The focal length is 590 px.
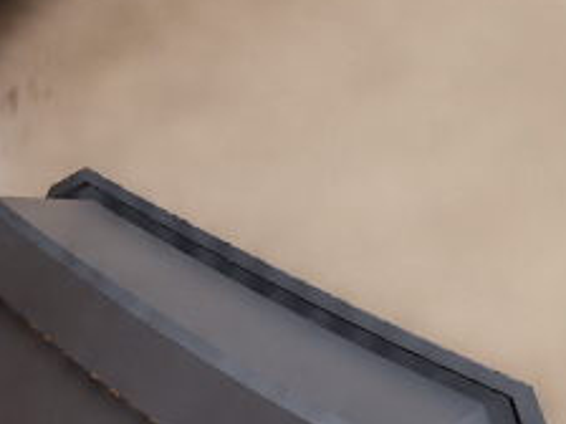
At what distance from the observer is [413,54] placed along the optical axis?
0.548ft

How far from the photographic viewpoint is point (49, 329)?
0.14 metres

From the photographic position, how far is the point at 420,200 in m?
0.16

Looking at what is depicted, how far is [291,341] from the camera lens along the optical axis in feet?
0.46

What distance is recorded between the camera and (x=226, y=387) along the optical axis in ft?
0.38

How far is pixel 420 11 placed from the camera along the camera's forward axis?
168 mm

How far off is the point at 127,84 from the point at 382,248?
11.1 centimetres

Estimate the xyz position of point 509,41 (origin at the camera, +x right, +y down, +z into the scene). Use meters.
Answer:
(0.065, -0.048, 0.156)

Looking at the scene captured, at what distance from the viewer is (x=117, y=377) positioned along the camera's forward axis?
125 mm

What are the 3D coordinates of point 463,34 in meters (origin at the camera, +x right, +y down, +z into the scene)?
(0.053, -0.051, 0.162)

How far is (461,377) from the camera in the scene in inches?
5.76

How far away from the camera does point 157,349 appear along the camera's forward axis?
4.79 inches

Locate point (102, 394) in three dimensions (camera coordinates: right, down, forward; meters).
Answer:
(-0.042, 0.043, 0.130)
